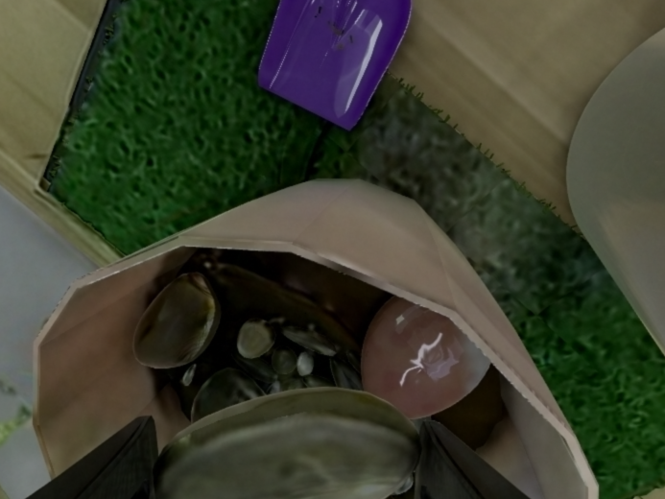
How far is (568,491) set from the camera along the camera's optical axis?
13.8 centimetres

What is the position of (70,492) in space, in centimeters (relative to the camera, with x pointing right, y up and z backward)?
(-3.8, -3.5, -6.0)

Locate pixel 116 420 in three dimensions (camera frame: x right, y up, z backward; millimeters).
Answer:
(-108, -85, -207)

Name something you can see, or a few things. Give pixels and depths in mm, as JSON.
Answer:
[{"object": "flat pebble", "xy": [256, 446], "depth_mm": 77}, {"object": "olive tan stone", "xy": [259, 337], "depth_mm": 206}, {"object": "dark brown pebble", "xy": [196, 307], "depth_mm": 196}, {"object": "purple shovel", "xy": [301, 39], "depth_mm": 253}]

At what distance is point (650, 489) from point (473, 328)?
1.050 feet

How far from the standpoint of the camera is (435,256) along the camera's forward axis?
148 millimetres

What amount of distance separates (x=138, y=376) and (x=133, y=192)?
154 mm

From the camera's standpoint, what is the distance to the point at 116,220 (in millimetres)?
330

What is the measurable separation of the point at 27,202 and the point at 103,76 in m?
0.145

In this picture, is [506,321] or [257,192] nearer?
[506,321]

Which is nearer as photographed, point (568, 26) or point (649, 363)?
point (568, 26)

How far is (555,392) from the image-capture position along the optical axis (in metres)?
0.311

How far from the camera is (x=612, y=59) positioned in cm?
23.9

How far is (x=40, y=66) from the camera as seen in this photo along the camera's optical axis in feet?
0.995

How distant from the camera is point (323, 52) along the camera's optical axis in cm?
25.5

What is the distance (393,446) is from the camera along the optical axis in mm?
82

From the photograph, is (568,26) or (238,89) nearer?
(568,26)

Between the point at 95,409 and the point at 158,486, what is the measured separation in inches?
5.26
